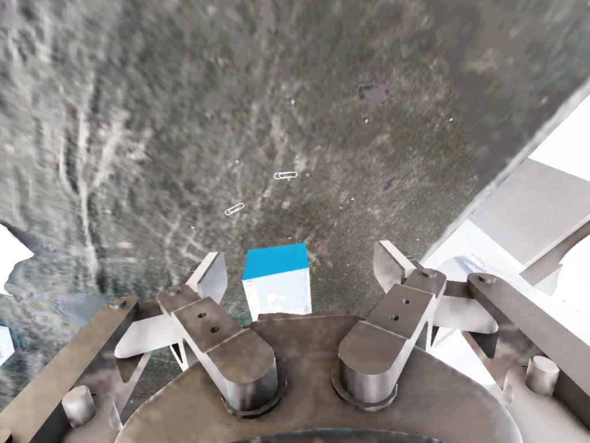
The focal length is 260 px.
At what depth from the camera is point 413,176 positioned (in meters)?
0.31

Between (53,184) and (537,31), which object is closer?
(537,31)

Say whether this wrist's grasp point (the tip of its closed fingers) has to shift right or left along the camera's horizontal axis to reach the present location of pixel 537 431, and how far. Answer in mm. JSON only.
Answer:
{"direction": "right", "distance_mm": 48}

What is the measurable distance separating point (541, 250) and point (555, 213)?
0.06 m

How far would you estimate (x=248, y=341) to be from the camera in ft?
0.21

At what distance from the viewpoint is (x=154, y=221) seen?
330mm

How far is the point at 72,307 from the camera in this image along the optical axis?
16.01 inches

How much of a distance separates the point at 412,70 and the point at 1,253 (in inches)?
20.26

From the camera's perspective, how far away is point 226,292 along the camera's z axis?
400 mm

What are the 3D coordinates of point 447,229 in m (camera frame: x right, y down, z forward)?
(0.210, 0.011, 0.351)

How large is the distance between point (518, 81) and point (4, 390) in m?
0.99

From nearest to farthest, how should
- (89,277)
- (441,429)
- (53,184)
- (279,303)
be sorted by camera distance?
(441,429) → (279,303) → (53,184) → (89,277)

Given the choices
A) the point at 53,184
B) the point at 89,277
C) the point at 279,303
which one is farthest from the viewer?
the point at 89,277

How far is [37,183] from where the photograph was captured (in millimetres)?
298

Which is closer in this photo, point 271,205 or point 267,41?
point 267,41

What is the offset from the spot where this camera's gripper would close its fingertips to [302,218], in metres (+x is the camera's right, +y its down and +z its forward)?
(0.007, -0.026, 0.181)

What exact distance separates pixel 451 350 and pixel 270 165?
1.633ft

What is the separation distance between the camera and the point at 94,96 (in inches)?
9.98

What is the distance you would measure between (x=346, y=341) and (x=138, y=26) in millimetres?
300

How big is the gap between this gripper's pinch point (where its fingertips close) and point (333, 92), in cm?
18.8

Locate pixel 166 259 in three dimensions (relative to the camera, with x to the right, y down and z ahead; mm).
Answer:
(-182, 53, 362)

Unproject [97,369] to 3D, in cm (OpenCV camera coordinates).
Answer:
(-5.5, 4.1, 7.2)

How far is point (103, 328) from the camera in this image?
8.3 centimetres

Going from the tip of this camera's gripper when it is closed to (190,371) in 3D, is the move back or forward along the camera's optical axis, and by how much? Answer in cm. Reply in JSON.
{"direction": "back", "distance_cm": 8.7}

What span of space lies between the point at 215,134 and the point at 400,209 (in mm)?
243

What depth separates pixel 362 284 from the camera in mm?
400

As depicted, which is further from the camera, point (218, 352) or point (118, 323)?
point (118, 323)
